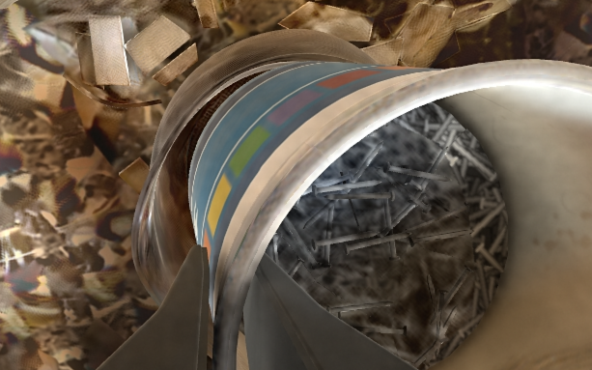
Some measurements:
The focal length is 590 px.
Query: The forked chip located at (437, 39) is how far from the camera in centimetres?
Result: 39.1 cm
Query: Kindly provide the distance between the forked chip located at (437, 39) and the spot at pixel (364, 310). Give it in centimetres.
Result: 26.2 cm
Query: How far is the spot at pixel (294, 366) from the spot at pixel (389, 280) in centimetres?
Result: 10.3 cm
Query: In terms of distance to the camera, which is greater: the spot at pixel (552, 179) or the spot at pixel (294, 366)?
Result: the spot at pixel (552, 179)
